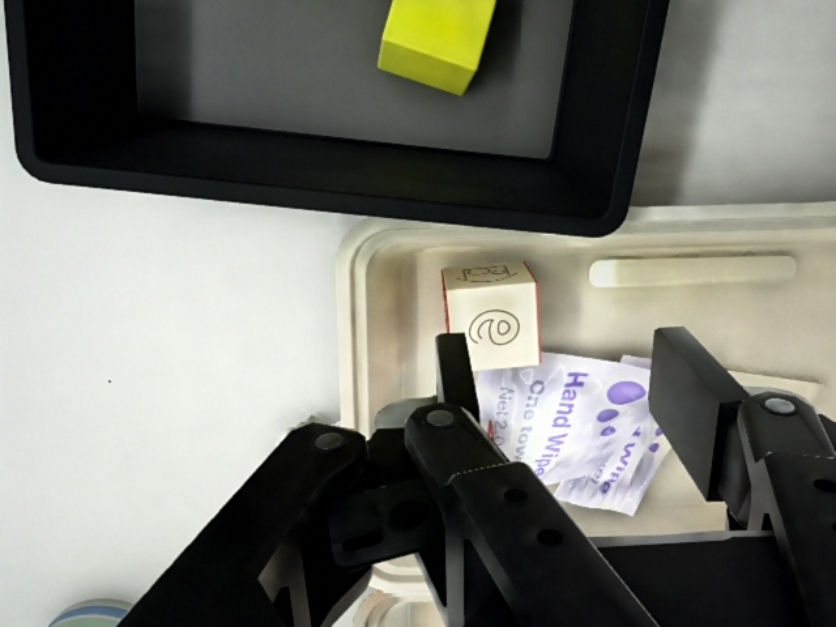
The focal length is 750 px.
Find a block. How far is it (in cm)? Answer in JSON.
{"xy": [507, 299], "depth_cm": 24.4}
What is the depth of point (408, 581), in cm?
27.8
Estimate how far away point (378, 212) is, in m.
0.21
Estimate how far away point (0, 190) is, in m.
0.26
